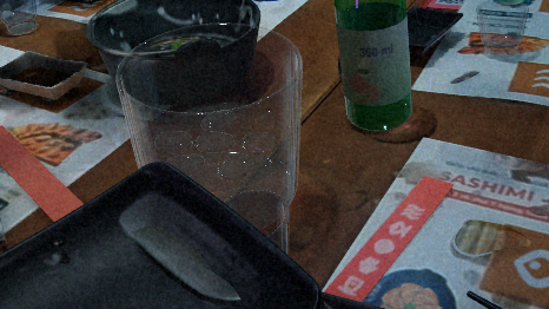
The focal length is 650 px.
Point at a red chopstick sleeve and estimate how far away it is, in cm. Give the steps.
Location: (6, 150)
Edges: (17, 182), (38, 161)
Apparent size = √((38 − 17)² + (182 − 161)²) = 30 px
Real size ≈ 2.7 cm
Distance from the camera = focal length × real size ÷ apparent size = 650 × 2.7 ÷ 30 = 58.5 cm
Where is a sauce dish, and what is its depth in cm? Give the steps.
Location: (59, 77)
Edges: (2, 66), (78, 82)
Apparent size = √((78 − 2)² + (82 − 66)²) = 78 px
Real size ≈ 8.7 cm
Distance from the camera = focal length × real size ÷ apparent size = 650 × 8.7 ÷ 78 = 72.5 cm
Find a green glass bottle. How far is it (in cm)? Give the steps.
Location: (362, 8)
Edges: (335, 17), (406, 11)
Apparent size = √((406 − 335)² + (17 − 11)²) = 71 px
Real size ≈ 6.1 cm
Distance from the camera = focal length × real size ÷ apparent size = 650 × 6.1 ÷ 71 = 55.8 cm
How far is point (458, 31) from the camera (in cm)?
77.5
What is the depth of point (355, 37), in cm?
56.3
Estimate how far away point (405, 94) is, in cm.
59.7
